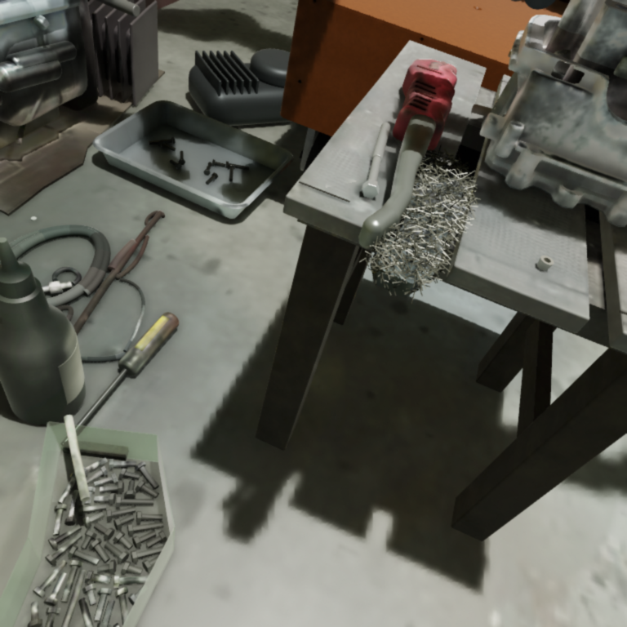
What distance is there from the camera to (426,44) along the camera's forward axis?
57.5 centimetres

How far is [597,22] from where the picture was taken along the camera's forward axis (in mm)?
292

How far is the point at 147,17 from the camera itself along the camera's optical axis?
88.1cm

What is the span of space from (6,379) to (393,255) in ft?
1.244

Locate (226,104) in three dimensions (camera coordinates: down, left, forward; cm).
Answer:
(-37.1, 15.4, 89.4)

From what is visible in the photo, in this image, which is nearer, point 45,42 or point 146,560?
point 146,560

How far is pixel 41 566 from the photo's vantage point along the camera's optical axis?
41.4cm

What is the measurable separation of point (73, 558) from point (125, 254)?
37.2 cm

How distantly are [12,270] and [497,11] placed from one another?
0.700 m

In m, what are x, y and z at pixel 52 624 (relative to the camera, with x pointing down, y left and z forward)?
(0.239, 0.200, 0.387)

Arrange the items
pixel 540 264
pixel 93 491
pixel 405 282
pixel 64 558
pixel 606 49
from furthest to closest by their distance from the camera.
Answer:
1. pixel 93 491
2. pixel 64 558
3. pixel 606 49
4. pixel 540 264
5. pixel 405 282

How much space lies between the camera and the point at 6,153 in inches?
29.76

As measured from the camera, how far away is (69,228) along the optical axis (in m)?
0.666

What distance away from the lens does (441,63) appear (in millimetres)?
386

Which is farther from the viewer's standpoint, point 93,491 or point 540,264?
point 93,491

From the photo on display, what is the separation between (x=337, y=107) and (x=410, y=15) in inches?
5.30

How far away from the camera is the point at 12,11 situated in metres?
0.610
